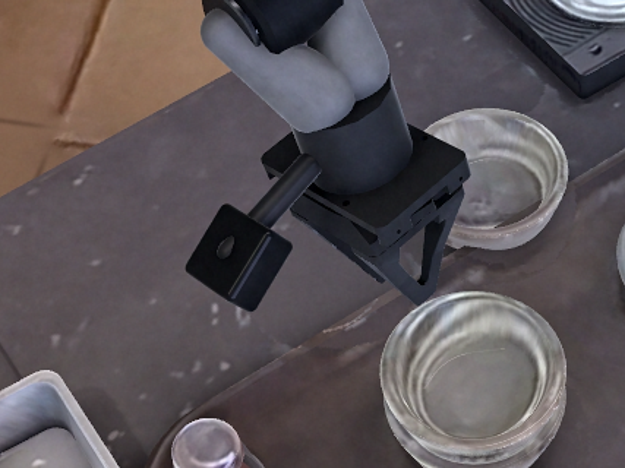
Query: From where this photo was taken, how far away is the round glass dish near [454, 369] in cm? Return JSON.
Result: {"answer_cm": 93.3}
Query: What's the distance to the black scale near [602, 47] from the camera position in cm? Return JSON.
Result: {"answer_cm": 107.8}
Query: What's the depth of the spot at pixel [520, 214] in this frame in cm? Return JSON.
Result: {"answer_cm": 101.8}
